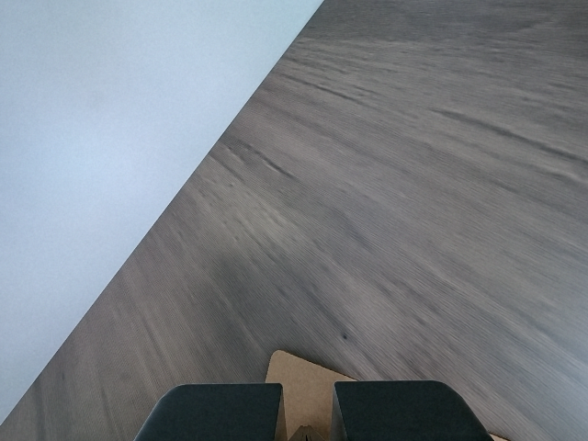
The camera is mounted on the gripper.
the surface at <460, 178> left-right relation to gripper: right
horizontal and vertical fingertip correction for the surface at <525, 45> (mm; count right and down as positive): (127, -200)
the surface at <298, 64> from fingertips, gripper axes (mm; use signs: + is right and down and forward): (-4, -226, 150)
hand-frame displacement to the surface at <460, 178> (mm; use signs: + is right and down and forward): (85, -125, 37)
